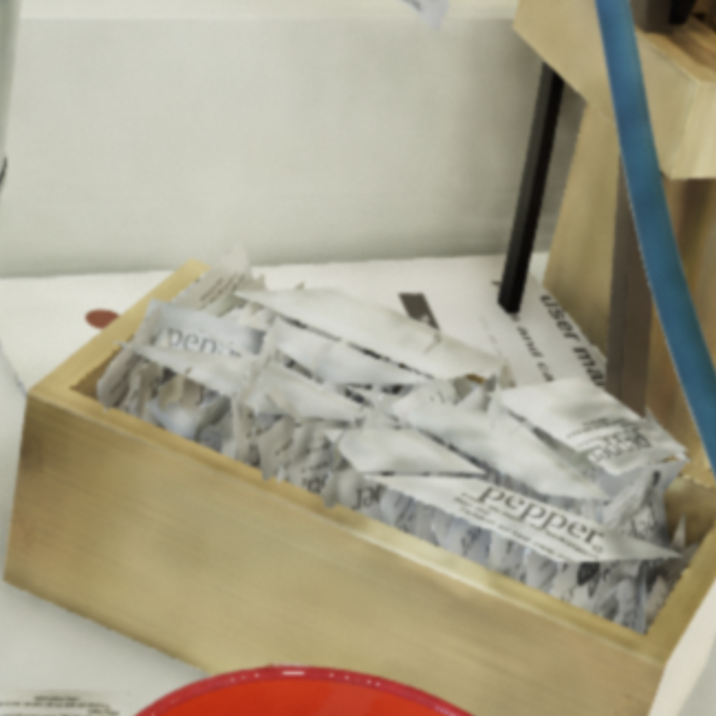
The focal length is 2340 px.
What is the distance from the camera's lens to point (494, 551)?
0.571 meters

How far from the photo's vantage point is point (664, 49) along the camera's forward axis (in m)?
0.674

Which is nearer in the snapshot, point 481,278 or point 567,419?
point 567,419

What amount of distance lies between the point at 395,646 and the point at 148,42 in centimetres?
23.8

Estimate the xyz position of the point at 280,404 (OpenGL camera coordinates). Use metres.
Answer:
(-0.019, -0.012, -0.592)

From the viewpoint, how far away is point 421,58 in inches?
30.62

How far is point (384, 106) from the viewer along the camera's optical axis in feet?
2.569

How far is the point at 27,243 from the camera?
0.758m

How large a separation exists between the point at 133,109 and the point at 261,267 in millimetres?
81

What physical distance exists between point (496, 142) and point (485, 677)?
0.918ft

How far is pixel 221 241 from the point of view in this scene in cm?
78.8

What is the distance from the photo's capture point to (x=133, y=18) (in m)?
0.728

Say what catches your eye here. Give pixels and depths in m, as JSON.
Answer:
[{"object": "pepper packet", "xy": [569, 410], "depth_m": 0.617}, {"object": "blue cord", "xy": [688, 366], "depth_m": 0.509}]

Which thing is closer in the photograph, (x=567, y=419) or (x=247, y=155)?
(x=567, y=419)

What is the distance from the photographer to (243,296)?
0.635 meters

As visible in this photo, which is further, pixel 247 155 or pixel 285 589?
pixel 247 155

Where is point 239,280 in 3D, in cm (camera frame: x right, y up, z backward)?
(-3.3, 2.1, -64.9)

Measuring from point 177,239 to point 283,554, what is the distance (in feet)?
0.711
